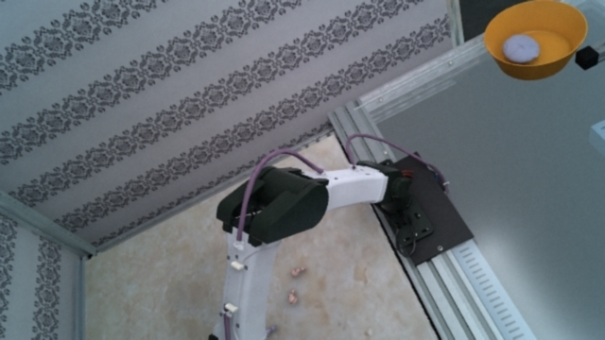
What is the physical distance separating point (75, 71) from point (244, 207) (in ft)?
1.74

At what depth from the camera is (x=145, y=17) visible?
2.834 feet

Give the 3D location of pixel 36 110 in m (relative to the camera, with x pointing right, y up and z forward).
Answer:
(-0.525, 0.119, 0.935)

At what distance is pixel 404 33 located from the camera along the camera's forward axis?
42.08 inches

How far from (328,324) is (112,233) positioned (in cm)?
69.0

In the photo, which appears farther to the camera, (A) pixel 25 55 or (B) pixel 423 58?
(B) pixel 423 58

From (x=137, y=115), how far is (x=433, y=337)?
0.73 meters

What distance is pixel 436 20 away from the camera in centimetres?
106.8

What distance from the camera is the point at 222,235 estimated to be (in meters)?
1.08

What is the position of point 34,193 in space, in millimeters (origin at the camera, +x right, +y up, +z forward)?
(-616, -53, 1087)

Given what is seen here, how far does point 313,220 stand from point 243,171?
630 mm

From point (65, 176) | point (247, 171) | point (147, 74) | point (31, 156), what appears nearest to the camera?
point (147, 74)

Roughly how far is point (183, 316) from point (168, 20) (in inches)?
23.72

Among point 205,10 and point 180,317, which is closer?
point 205,10

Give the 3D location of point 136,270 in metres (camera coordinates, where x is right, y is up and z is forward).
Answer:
(-0.392, -0.238, 1.120)

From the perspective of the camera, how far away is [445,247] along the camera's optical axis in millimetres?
871

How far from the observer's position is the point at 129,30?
873 millimetres

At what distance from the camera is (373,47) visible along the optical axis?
107.3 cm

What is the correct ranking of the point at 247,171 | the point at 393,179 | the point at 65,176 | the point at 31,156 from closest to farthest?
the point at 393,179 < the point at 31,156 < the point at 65,176 < the point at 247,171

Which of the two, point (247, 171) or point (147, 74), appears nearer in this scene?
point (147, 74)

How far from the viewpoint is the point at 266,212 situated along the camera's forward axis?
587mm

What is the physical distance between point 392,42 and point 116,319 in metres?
0.88

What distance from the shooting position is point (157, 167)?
114.3cm
